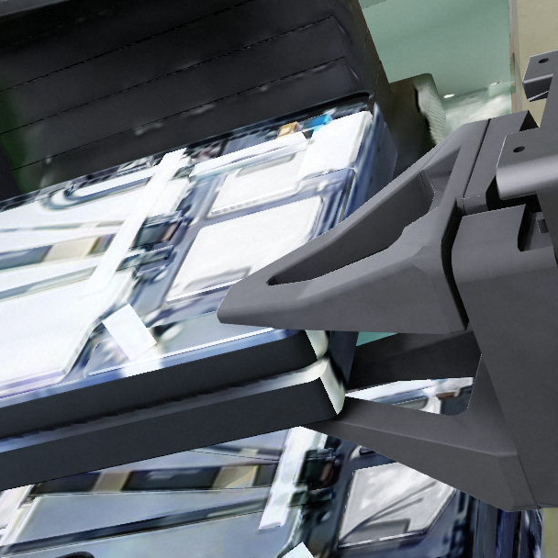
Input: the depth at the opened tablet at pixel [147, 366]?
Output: 314mm
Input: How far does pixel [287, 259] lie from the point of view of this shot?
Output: 319mm
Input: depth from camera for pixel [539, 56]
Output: 288mm
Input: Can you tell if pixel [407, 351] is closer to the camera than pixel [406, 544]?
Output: Yes
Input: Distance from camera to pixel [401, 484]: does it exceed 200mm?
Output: Yes
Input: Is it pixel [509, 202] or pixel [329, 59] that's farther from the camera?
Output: Pixel [329, 59]
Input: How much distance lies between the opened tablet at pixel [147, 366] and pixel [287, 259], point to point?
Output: 45mm
